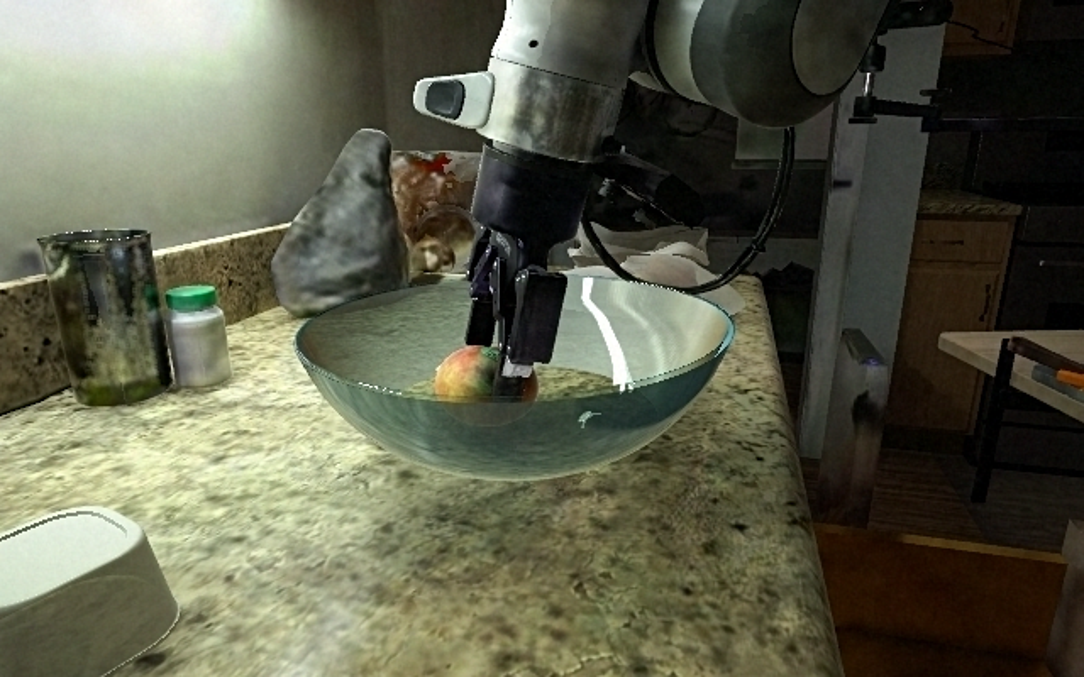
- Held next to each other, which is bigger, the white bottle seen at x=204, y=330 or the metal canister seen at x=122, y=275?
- The metal canister.
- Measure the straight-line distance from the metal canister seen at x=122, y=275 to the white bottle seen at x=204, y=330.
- About 0.08 m.
